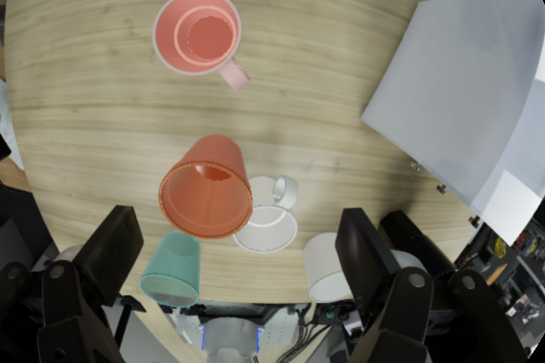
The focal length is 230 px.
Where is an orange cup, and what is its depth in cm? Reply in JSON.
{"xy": [213, 164], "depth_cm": 15.9}
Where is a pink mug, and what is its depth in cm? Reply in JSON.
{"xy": [205, 37], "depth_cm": 18.8}
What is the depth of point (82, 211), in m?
0.287
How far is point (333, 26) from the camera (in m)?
0.185
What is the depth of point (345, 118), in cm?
23.0
